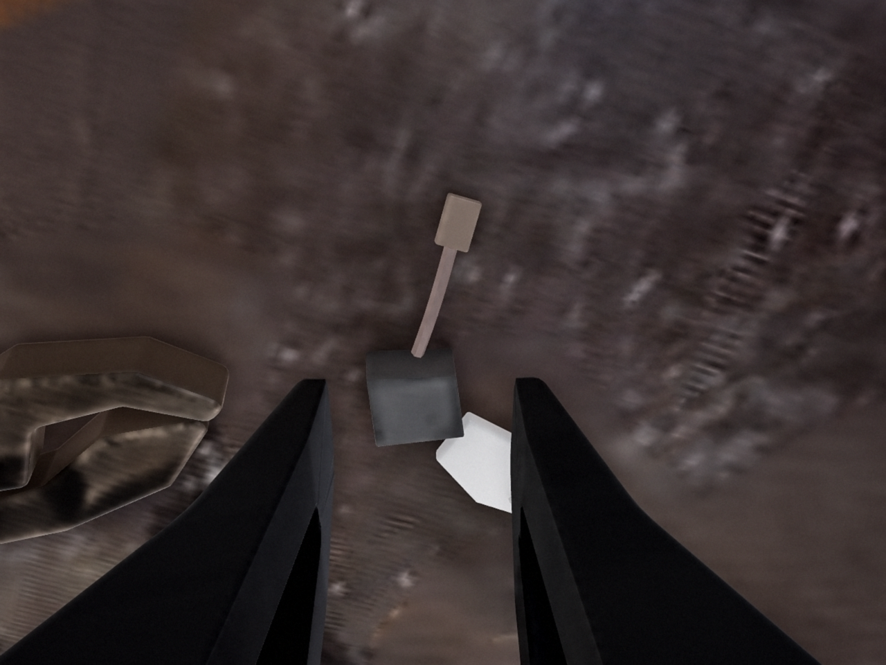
Determine how far the end effector tips are from the spot at pixel (120, 344). [centimeters] A rough figure will do.
-> 4 cm
Is the spot at pixel (21, 356) located on the left relative to the gripper in this image?
[A] Yes
[B] No
-> [A] Yes
